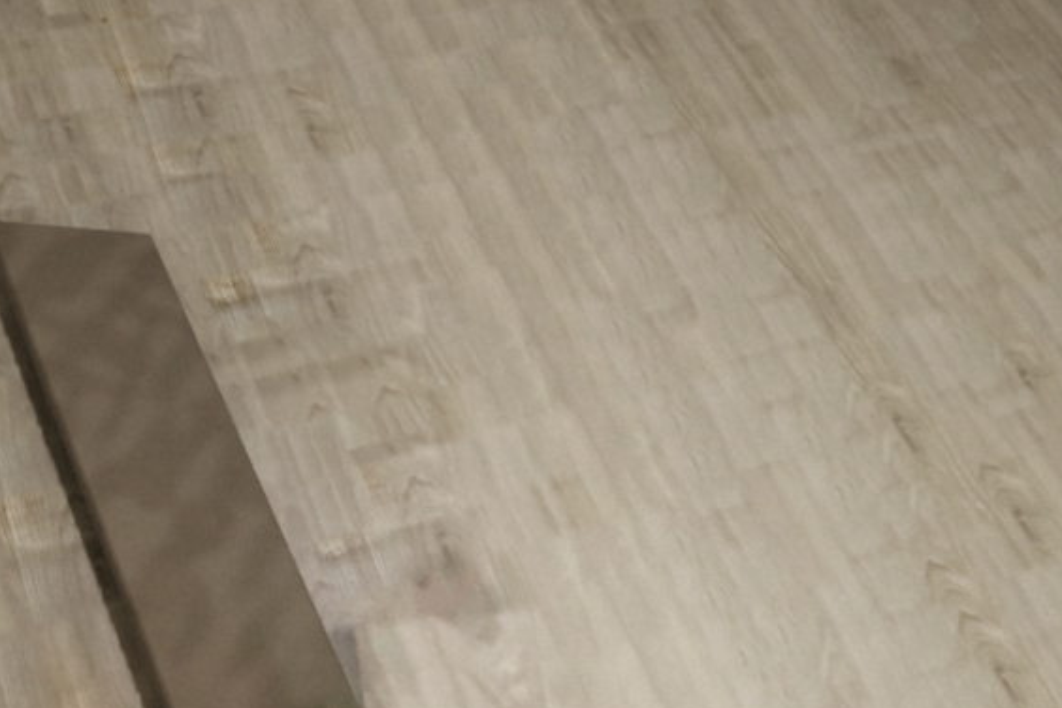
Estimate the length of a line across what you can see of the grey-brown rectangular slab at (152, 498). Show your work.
Physical size ≈ 14.7 cm
Edges: (94, 524), (248, 456)
Size in pixels = √((248 − 94)² + (524 − 456)²) = 168 px
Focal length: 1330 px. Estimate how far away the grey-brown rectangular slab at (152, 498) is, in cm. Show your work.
Depth = focal length × physical size / size in pixels = 1330 × 14.7 / 168 = 116.4 cm
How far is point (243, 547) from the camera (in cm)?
115.7
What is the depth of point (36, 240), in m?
1.284
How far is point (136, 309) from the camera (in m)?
1.263
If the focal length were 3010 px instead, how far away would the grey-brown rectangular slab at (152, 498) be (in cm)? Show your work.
Depth = focal length × physical size / size in pixels = 3010 × 14.7 / 168 = 263.4 cm
